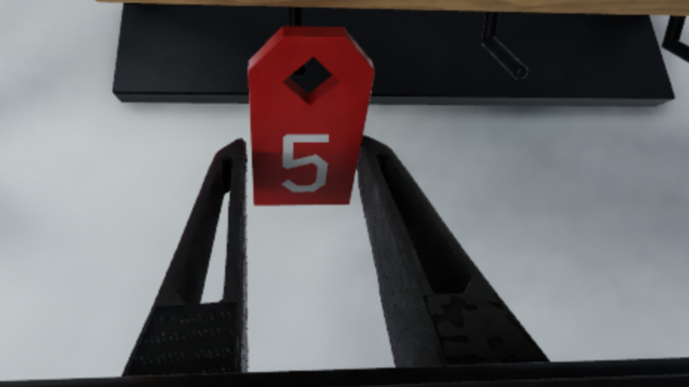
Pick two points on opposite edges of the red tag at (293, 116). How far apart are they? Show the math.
Physical span: about 3.0 cm
Opposite edges: (250, 116), (365, 116)
Span in the image = 365 - 250 = 115 px
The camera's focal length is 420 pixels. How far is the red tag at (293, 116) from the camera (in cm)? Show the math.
Distance = focal length * physical span / span in the image = 420 * 3.0 / 115 = 11.0 cm
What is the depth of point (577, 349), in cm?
19.3
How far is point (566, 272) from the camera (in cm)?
20.4
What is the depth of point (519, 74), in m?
0.12
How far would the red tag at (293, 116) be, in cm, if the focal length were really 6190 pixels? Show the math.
Distance = focal length * physical span / span in the image = 6190 * 3.0 / 115 = 161.5 cm
